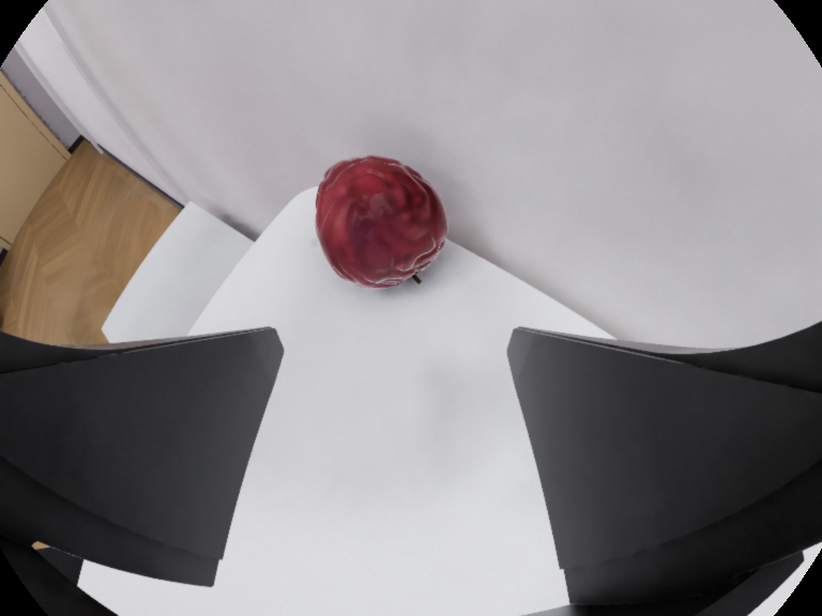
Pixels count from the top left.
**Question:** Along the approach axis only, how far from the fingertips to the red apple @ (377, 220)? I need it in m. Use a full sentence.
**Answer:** The forward offset of the red apple @ (377, 220) from the gripper's fingertips along the tool axis is 0.060 m.

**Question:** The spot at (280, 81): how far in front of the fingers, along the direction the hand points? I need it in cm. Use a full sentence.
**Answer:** Ignoring sideways offset, the spot at (280, 81) is ahead of the fingertips along the gripper's pointing direction by 15.6 cm.

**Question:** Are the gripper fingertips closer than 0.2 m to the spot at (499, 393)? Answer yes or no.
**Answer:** yes

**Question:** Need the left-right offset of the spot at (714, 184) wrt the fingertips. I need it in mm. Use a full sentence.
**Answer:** The lateral shift required before the jaws line up with the spot at (714, 184) is 121 mm right.

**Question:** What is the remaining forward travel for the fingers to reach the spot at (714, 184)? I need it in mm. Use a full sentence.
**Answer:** Counting only the direction the gripper points, the spot at (714, 184) is ahead of the jaw tips by 23 mm.

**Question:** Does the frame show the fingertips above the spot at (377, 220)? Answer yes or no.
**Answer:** No.

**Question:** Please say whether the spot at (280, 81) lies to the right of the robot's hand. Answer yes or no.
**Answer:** no

